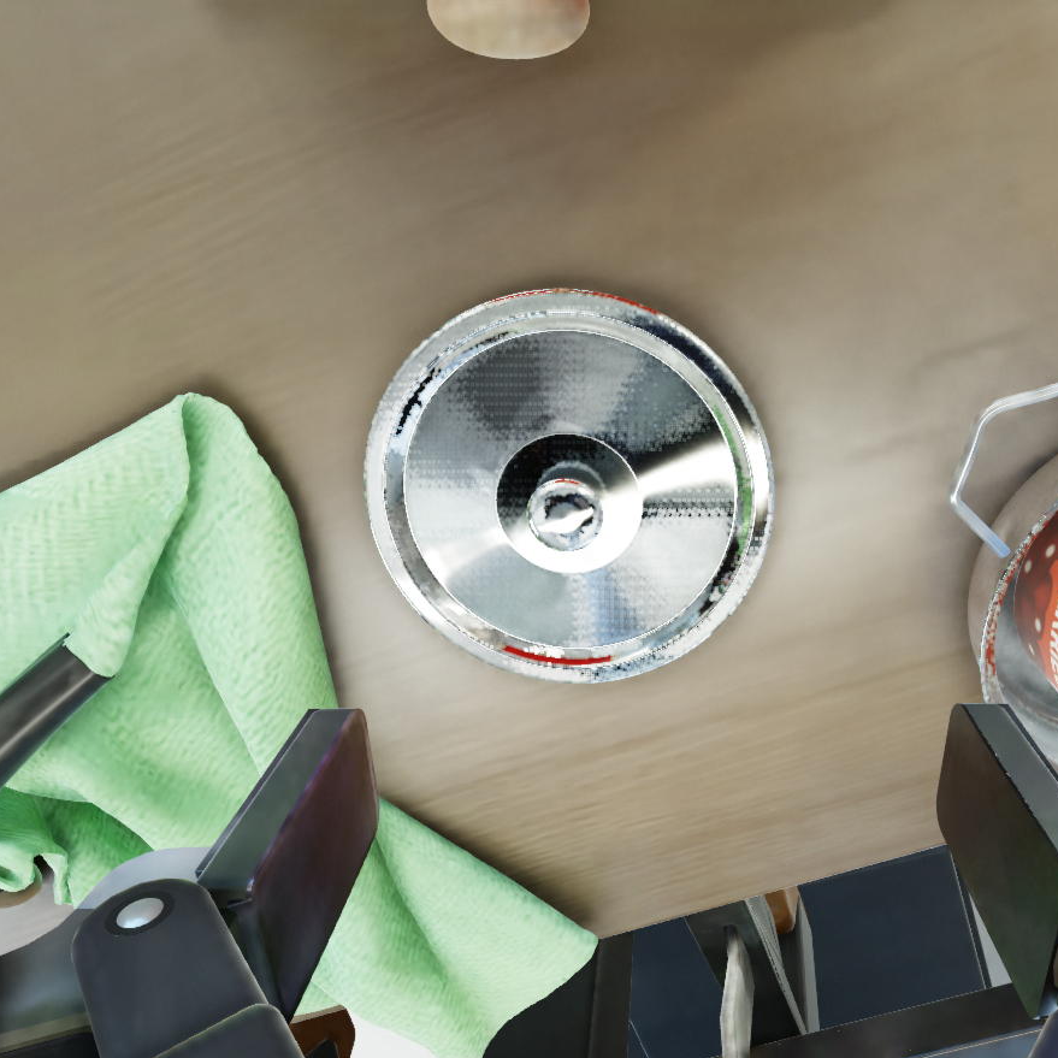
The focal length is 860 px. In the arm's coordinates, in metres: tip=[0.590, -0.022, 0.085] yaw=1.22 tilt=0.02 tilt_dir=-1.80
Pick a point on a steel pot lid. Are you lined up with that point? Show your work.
Steel pot lid: at (598, 464)
Where the gripper would land: (662, 547)
Offset right in the image ~ -0.016 m
Offset up in the image ~ 0.022 m
Image right, in the arm's axes = (cos(yaw), sin(yaw)) = (cos(1.22), sin(1.22)) = (0.344, 0.939)
Image up, in the arm's axes = (-sin(yaw), cos(yaw)) = (-0.939, 0.344)
Move = offset right * image right + offset up * image up = -0.016 * (0.344, 0.939) + 0.022 * (-0.939, 0.344) = (-0.026, -0.007) m
Target = tip + move = (0.590, -0.022) + (-0.026, -0.007) = (0.564, -0.029) m
Distance to move = sqrt((-0.026)**2 + (-0.007)**2) = 0.027 m
Lined up (within 0.02 m)? 0.027 >= 0.02, so no
